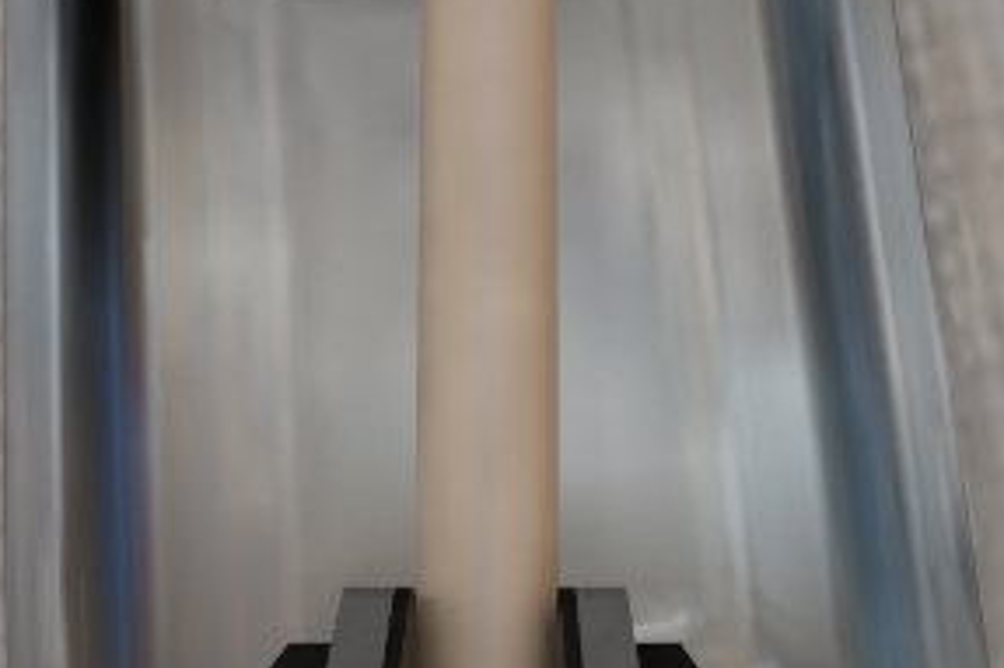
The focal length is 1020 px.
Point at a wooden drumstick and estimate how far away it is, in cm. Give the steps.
Pixel: (477, 267)
Opposite edges: (419, 106), (556, 106)
Span in pixels = 556 − 419 = 137 px
Physical span ≈ 1.5 cm
Distance from the camera = focal length × physical span ÷ span in pixels = 1020 × 1.5 ÷ 137 = 11.2 cm
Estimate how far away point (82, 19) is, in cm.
22.1
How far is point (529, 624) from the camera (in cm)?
10.3
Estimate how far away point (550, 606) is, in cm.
10.6
